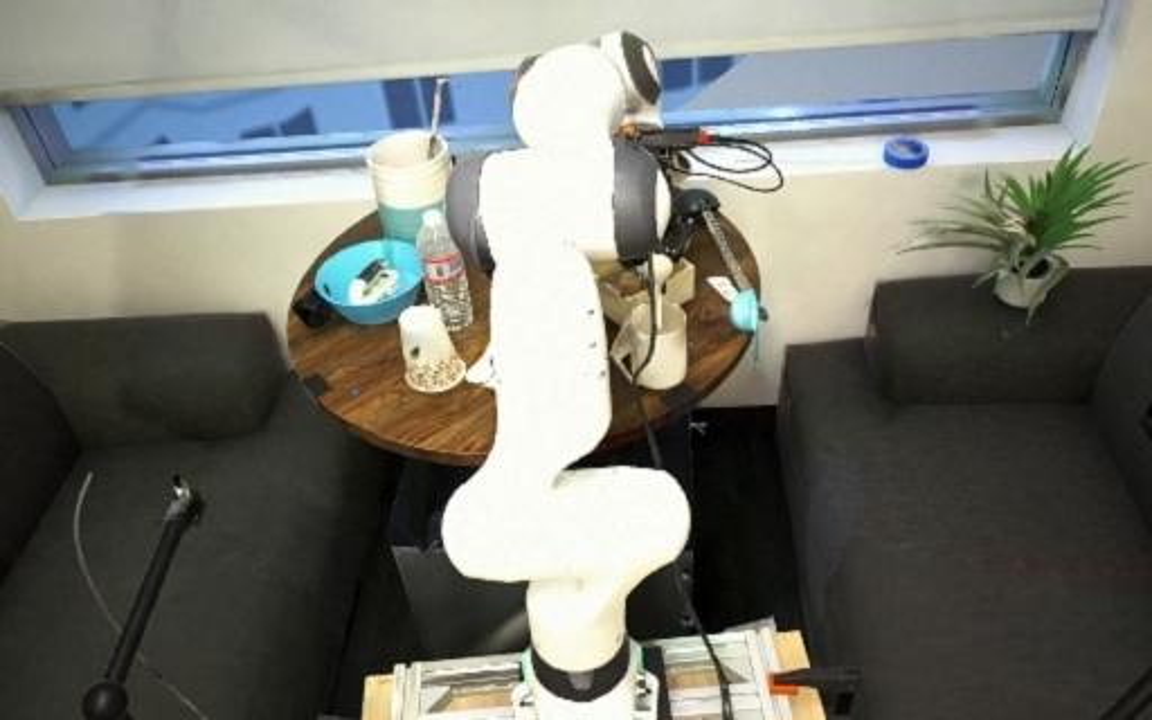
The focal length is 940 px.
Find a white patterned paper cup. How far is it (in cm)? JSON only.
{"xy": [424, 370], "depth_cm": 133.3}
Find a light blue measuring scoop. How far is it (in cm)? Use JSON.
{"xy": [741, 311], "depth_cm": 137.0}
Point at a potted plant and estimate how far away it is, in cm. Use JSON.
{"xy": [1054, 201], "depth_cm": 198.8}
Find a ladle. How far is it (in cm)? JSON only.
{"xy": [696, 199], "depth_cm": 156.7}
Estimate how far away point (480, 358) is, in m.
1.41
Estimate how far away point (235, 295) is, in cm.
236.6
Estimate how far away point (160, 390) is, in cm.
217.6
